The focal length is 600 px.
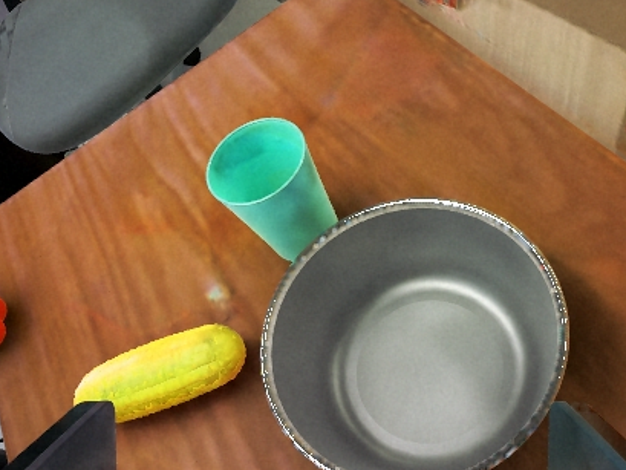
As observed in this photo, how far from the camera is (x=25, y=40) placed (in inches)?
43.15

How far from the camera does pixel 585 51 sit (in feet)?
1.01

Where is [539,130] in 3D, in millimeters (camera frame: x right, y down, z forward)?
(119, -55, 313)

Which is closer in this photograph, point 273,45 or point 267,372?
point 267,372

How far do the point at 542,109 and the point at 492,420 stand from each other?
168mm

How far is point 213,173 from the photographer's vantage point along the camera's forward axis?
0.953 ft

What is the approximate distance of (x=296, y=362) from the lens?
0.26 meters

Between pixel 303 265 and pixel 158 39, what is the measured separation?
799 millimetres

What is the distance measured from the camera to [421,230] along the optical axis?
27.0 centimetres

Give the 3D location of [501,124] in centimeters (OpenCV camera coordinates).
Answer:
(10.2, -6.0, 32.4)

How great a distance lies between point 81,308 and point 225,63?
19.7 centimetres

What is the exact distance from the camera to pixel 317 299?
278 mm

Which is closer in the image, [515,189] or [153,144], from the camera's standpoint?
[515,189]

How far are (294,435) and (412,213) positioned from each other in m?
0.11

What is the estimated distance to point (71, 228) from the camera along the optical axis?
0.40 m

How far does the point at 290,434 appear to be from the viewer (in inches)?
8.78

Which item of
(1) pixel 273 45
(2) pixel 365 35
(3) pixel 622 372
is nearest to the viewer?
(3) pixel 622 372
